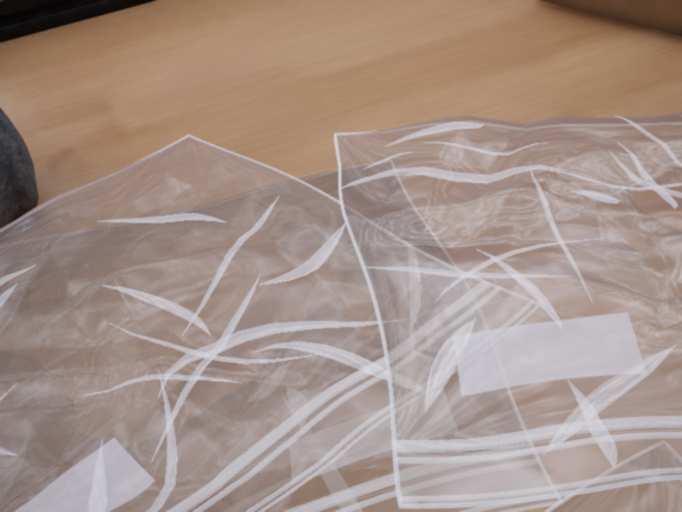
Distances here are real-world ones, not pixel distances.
Measured point to point, the spot at x=97, y=148 and the spot at x=114, y=120 are 0.021 meters apart.
The spot at x=667, y=112 has a depth from the camera of 0.350 meters.
The distance between the lens and the spot at x=114, y=120 is 0.400 meters.
